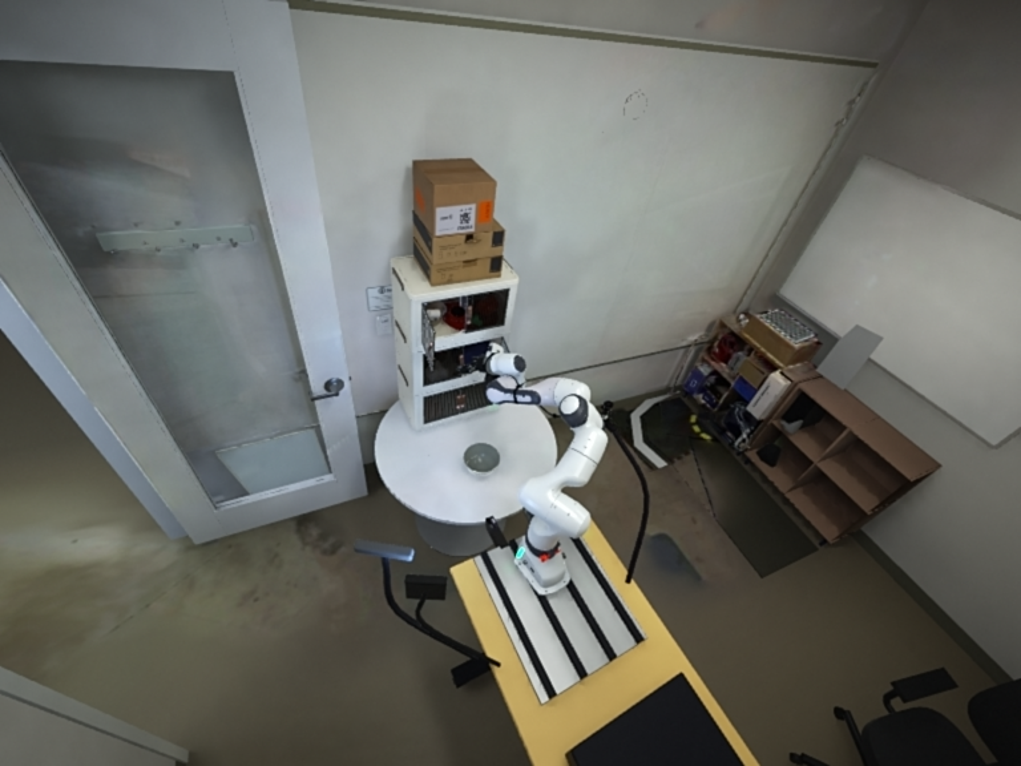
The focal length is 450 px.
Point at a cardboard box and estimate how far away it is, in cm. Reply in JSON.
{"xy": [438, 184], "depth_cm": 154.2}
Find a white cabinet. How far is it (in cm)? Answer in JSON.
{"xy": [439, 390], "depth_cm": 216.8}
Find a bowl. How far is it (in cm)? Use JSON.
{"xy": [480, 452], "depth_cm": 223.3}
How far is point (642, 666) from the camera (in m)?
1.53
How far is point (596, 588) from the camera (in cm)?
168.8
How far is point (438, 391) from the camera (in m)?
2.17
